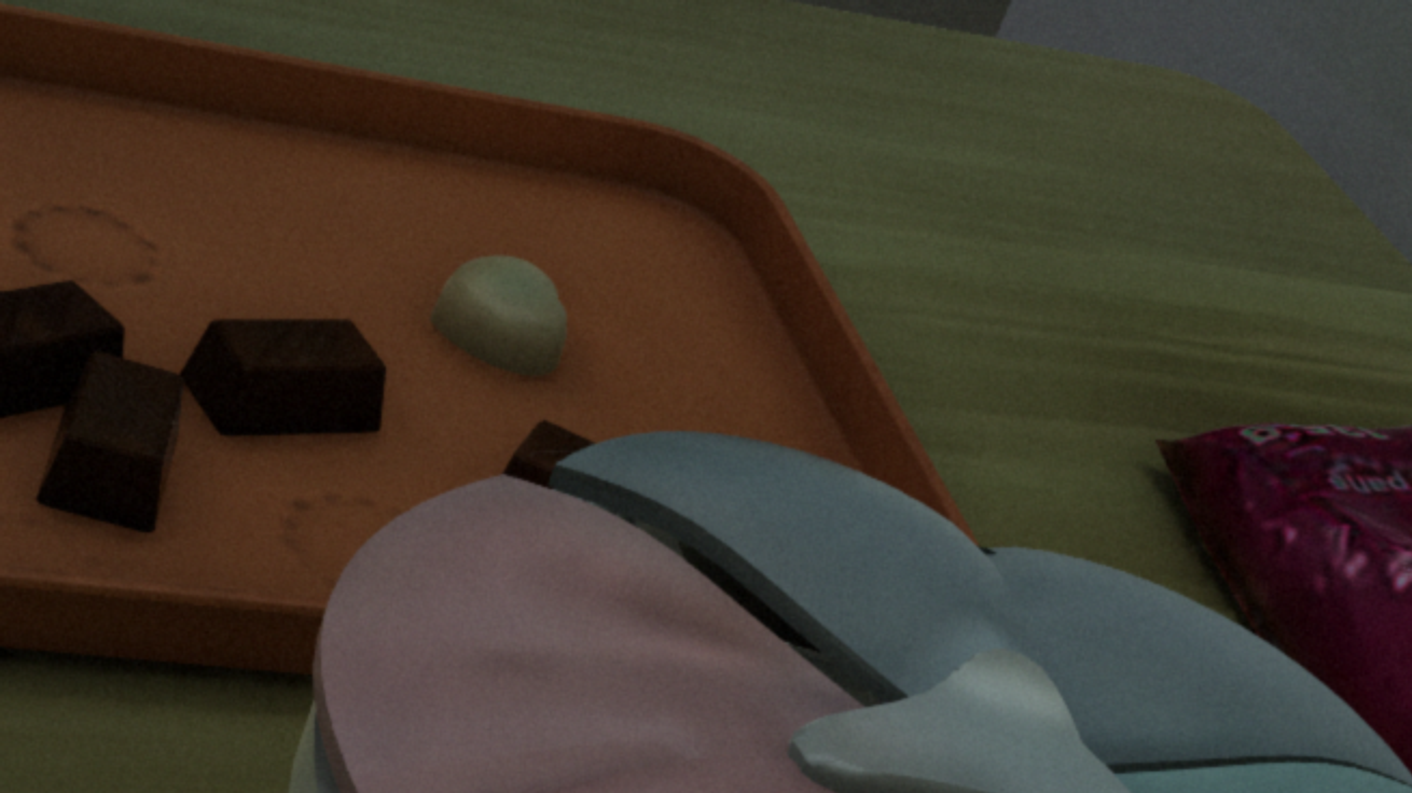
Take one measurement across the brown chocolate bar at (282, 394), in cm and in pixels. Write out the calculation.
Real span ≈ 2.5 cm
Edges: (282, 319), (282, 435)
Span in the image = 435 - 319 = 116 px
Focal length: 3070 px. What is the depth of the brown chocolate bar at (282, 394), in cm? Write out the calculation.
Depth = focal length · real span / span in the image = 3070 · 2.5 / 116 = 66.2 cm
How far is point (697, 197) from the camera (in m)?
0.770
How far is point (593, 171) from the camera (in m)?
0.764
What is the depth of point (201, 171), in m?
0.696
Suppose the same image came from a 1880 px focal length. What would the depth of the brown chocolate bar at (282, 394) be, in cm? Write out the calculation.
Depth = focal length · real span / span in the image = 1880 · 2.5 / 116 = 40.5 cm
